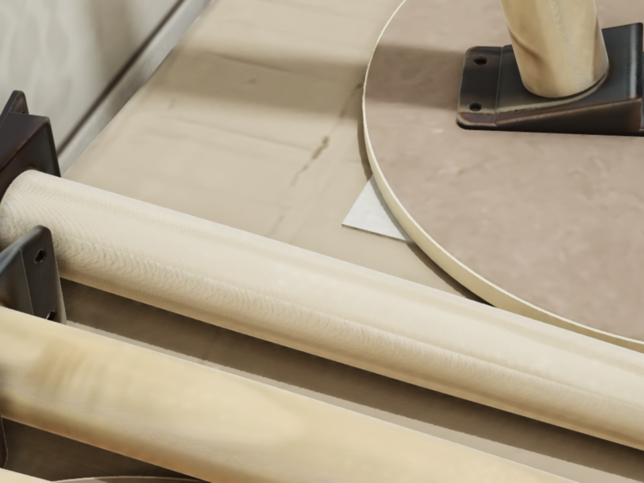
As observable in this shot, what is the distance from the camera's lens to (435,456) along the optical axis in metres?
0.497

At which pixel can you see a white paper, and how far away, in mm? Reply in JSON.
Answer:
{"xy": [373, 203], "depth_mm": 636}

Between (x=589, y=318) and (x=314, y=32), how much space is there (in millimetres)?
212

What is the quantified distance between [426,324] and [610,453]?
0.074m

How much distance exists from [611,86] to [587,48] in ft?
0.062

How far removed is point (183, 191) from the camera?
2.133 feet

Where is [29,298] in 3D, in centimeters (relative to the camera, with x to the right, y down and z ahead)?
(-10.1, 1.9, 57.2)

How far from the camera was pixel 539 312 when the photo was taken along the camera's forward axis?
0.577 metres

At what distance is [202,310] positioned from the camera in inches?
22.57

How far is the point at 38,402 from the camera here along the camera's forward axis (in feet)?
1.735

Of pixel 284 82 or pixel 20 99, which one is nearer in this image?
pixel 20 99

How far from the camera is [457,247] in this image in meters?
0.601

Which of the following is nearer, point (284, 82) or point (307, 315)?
point (307, 315)

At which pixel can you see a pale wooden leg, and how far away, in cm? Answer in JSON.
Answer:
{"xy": [455, 359], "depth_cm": 54.0}

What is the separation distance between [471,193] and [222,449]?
0.536ft

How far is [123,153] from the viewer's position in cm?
66.9

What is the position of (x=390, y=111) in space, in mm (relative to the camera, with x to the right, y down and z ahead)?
(27, -52, 659)

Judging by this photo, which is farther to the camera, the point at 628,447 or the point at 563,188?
the point at 563,188

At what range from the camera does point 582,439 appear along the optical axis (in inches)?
21.57
